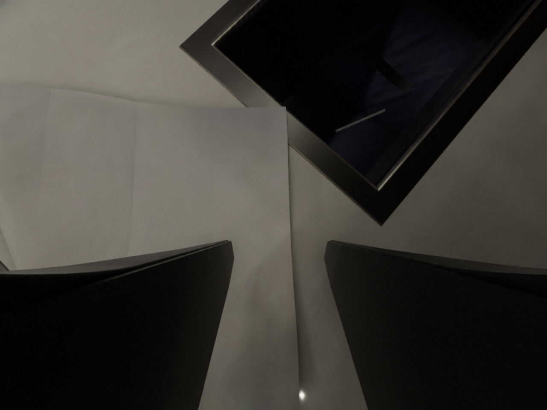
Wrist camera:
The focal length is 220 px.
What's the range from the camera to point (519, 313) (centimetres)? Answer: 2.2 cm
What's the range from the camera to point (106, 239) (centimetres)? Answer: 12.9 cm
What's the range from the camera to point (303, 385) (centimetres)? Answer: 13.0 cm
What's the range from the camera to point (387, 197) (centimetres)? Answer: 14.3 cm
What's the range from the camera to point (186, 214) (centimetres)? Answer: 13.6 cm
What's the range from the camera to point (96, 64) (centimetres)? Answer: 15.1 cm
